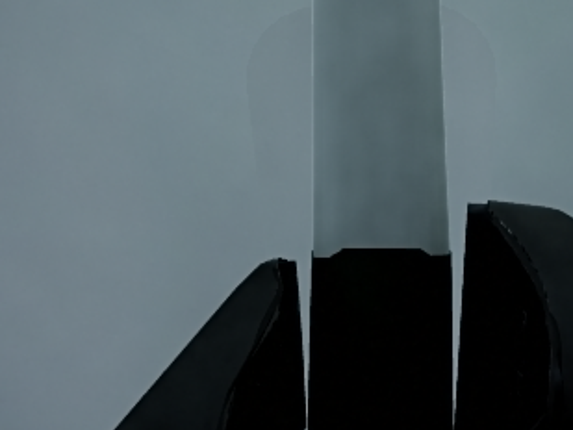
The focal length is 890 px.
**Is it point (x=245, y=319) or point (x=269, y=219) that's farther from the camera?**
Point (x=269, y=219)

**Is it point (x=253, y=13) or point (x=214, y=358) that's farther from the camera?**
Point (x=253, y=13)

**Is it point (x=262, y=63) or point (x=420, y=286) that's farther from the camera?**
Point (x=262, y=63)

**How far does point (x=345, y=345) lie from the point of view of this shot (inches)?**
4.8 inches

